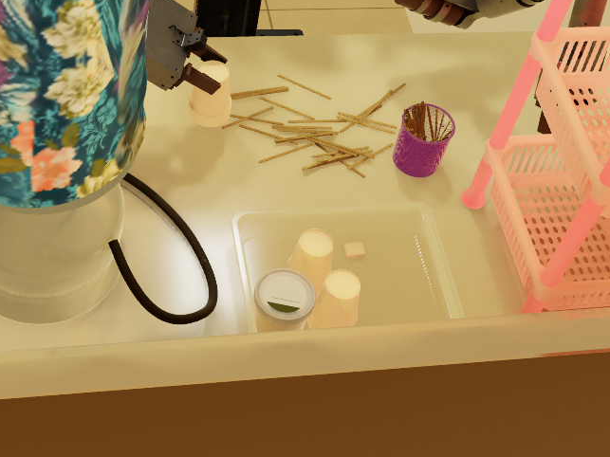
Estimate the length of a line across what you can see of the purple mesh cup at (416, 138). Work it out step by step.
Physical size: about 8.3 cm
Edge pixels: (398, 134), (446, 147)
Apparent size = sqrt((446 - 398)^2 + (147 - 134)^2) = 50 px
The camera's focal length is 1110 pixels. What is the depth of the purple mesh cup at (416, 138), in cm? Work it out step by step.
Distance = focal length * physical size / apparent size = 1110 * 8.3 / 50 = 184.3 cm
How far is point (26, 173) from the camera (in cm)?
131.1
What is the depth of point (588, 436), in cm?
202.1
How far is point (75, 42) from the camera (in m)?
1.173
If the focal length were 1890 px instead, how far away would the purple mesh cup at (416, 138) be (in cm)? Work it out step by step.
Distance = focal length * physical size / apparent size = 1890 * 8.3 / 50 = 313.7 cm
